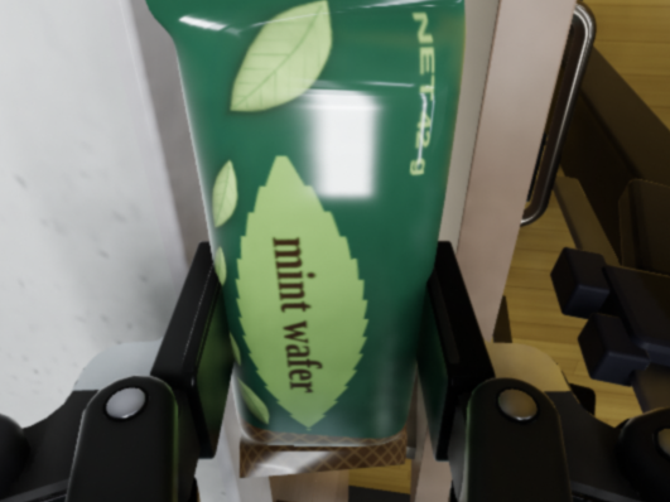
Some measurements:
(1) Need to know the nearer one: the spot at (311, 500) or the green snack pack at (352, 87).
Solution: green snack pack at (352, 87)
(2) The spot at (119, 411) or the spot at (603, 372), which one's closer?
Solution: spot at (119, 411)
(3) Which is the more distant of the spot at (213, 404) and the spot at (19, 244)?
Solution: spot at (19, 244)
